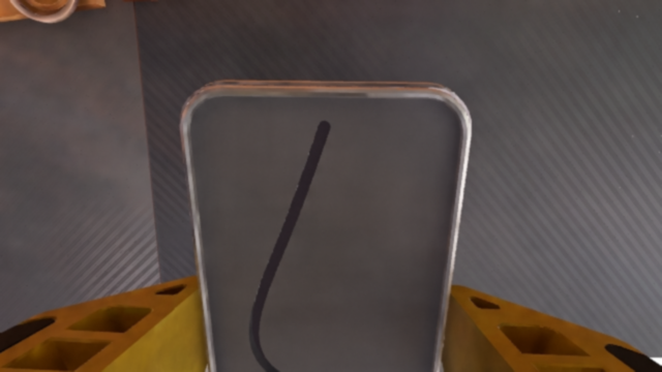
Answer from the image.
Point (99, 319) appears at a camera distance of 2.7in.
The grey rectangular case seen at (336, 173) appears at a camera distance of 2.8in.
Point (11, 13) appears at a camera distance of 6.2in.
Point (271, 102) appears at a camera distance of 2.7in.
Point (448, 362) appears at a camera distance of 3.2in.
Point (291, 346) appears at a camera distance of 3.4in.
